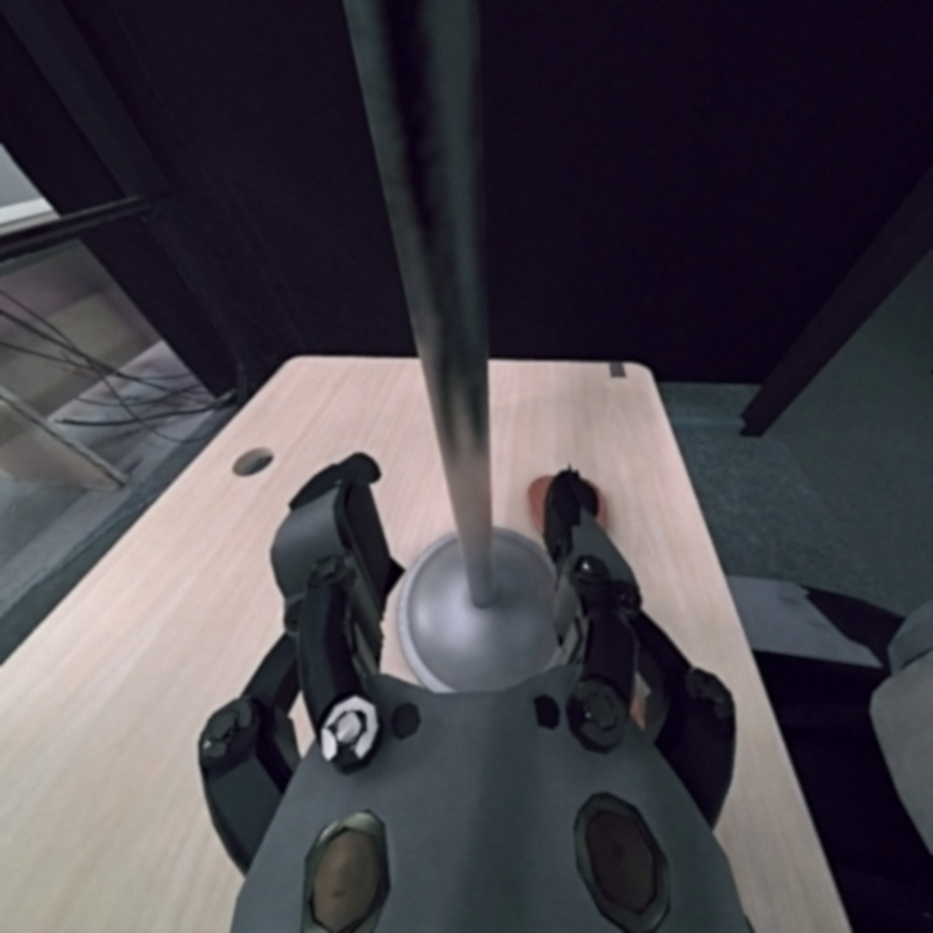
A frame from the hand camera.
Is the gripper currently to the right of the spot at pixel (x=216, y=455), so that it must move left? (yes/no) Yes
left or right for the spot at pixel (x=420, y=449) Left!
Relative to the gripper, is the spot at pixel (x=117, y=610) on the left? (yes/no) Yes
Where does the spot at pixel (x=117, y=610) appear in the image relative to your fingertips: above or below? Below.
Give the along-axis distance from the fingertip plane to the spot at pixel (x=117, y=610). Roughly 0.060 m.
